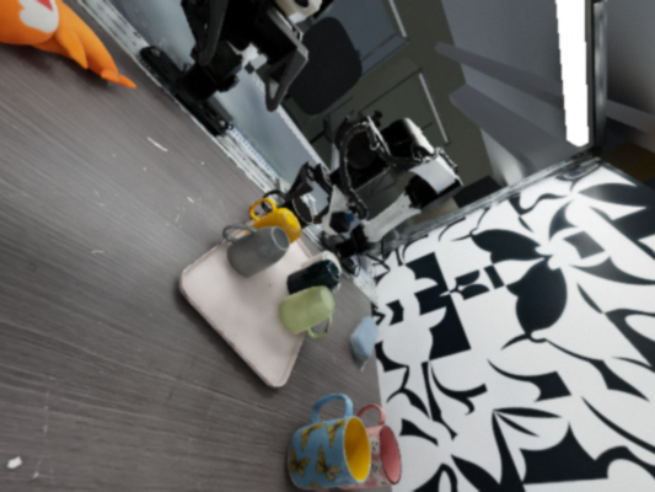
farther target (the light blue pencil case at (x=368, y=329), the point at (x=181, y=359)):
The light blue pencil case at (x=368, y=329)
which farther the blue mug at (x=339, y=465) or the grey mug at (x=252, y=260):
The grey mug
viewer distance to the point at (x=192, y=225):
49.6 cm
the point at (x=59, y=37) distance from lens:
38.0 cm
